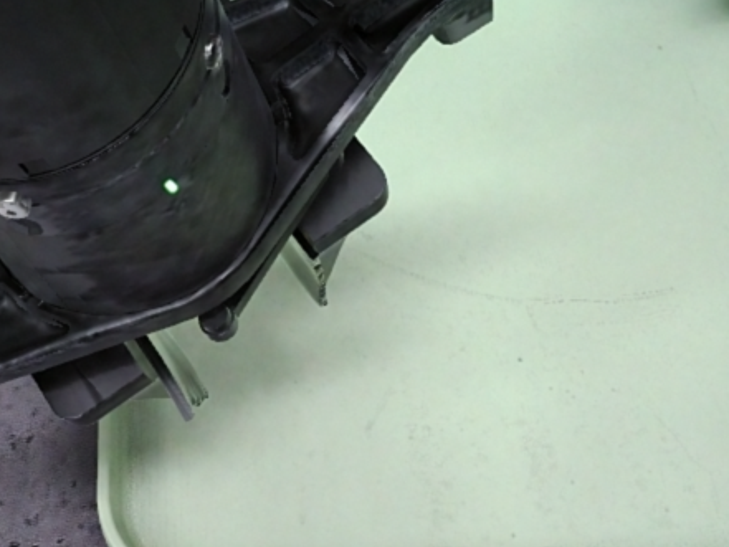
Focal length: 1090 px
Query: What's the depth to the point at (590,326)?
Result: In this image, the depth of the point at (590,326) is roughly 37.7 cm.
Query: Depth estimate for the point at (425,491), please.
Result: The camera is separated from the point at (425,491) by 33.5 cm.
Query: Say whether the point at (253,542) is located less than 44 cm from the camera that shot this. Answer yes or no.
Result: yes
